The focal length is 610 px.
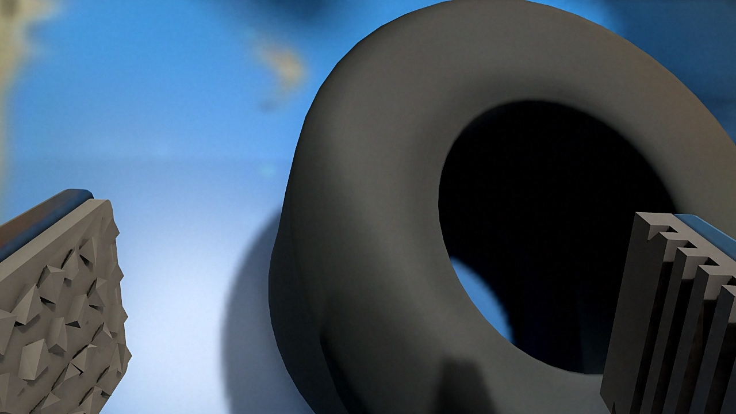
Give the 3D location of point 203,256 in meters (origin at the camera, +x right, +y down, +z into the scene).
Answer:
(-0.048, 0.014, 0.177)

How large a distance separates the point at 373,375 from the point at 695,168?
9.5 centimetres

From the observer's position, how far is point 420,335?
0.106 m

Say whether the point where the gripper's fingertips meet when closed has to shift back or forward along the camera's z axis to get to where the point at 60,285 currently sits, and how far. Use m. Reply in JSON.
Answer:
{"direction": "back", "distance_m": 0.016}

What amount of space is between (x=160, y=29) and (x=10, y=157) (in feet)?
0.204

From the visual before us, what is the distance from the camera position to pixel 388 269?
10.8 cm

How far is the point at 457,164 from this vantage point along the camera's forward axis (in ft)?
0.570

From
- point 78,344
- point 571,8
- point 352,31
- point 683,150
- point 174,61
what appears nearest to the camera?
point 78,344

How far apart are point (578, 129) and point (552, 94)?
0.014m

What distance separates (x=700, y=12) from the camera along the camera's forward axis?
0.301 metres

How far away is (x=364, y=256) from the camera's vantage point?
0.107 m

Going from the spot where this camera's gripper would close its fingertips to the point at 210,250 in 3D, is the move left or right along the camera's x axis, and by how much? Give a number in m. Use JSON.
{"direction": "left", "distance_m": 0.047}

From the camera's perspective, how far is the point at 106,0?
197 mm

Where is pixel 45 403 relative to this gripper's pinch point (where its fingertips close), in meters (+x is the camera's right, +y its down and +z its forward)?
(-0.030, 0.007, -0.018)

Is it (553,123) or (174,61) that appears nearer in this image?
(553,123)

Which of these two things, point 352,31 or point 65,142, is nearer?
point 65,142

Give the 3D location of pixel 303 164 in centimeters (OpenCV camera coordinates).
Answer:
(-1.2, -0.8, 11.2)

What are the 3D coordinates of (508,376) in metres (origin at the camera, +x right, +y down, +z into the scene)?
(0.025, 0.030, 0.109)

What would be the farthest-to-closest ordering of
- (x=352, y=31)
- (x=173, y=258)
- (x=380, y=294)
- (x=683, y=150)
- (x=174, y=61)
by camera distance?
(x=352, y=31) → (x=174, y=61) → (x=173, y=258) → (x=683, y=150) → (x=380, y=294)

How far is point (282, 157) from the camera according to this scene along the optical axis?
19.7 centimetres

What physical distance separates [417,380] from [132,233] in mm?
106

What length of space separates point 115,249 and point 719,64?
303 mm

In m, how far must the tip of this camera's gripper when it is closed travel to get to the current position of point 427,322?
0.038

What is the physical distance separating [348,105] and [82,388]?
0.071 metres

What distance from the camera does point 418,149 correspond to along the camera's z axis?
4.75 inches

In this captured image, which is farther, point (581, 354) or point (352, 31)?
point (352, 31)

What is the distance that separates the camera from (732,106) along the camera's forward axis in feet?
0.925
